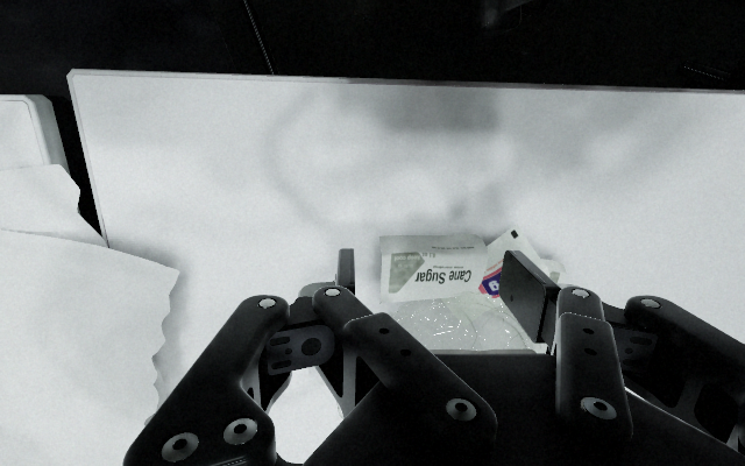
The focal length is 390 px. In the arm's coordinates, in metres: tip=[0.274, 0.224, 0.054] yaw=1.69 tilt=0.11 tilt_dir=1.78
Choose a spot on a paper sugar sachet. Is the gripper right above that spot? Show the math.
Paper sugar sachet: pixel (403, 262)
Spot straight below the gripper: (412, 243)
Gap right in the picture ≈ -0.006 m
Gap up in the picture ≈ -0.007 m
Picture right, in the arm's axes = (cos(yaw), sin(yaw)) = (cos(1.69), sin(1.69)) = (-0.119, 0.993)
Picture up, in the arm's axes = (-sin(yaw), cos(yaw)) = (-0.993, -0.119)
Move = gap right × picture right + gap up × picture up = -0.006 × (-0.119, 0.993) + (-0.007) × (-0.993, -0.119) = (0.008, -0.005) m
New position = tip + move = (0.274, 0.224) + (0.008, -0.005) = (0.282, 0.219) m
Distance to move = √(0.008² + (-0.005)²) = 0.009 m
Lined up (within 0.02 m)? 0.009 < 0.02, so yes
